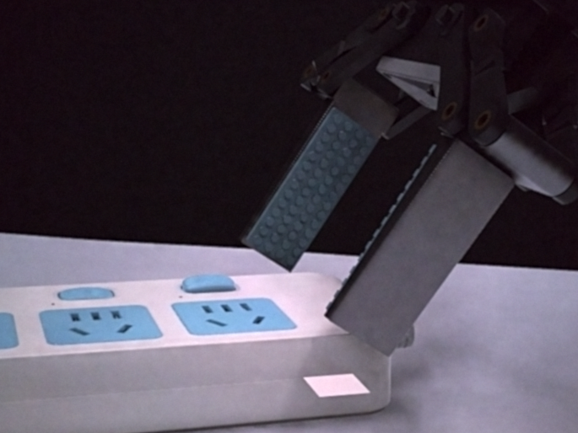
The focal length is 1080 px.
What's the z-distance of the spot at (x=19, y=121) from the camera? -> 156.5 cm
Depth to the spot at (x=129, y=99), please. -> 149.1 cm
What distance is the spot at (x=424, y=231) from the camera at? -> 31.2 cm
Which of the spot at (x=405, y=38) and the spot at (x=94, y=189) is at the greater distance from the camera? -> The spot at (x=94, y=189)
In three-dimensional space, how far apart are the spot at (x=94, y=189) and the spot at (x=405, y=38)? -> 122.4 cm
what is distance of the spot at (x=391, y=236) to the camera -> 30.9 cm
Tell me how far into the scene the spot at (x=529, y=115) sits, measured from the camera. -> 33.2 cm
